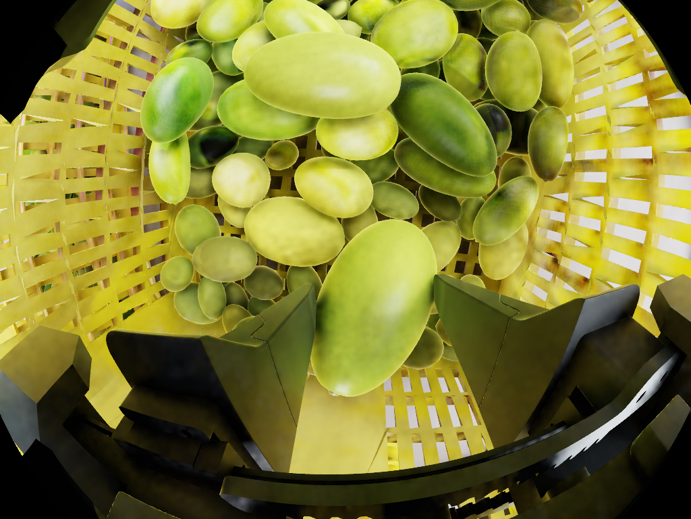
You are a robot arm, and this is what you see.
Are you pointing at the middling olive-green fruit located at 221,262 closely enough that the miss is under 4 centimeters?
No
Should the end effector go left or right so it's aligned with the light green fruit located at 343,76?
Left
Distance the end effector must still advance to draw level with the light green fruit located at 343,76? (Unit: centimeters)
About 1 centimeter
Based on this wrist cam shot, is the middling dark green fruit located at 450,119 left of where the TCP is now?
No
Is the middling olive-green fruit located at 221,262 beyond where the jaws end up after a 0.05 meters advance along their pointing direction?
Yes
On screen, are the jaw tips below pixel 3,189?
Yes
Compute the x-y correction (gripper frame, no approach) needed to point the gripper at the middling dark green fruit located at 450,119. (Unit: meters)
0.04 meters to the right, 0.08 meters up
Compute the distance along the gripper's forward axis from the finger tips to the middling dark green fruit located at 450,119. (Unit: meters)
About 0.03 meters
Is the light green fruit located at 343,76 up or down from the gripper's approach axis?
Up
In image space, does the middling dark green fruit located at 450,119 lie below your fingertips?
No
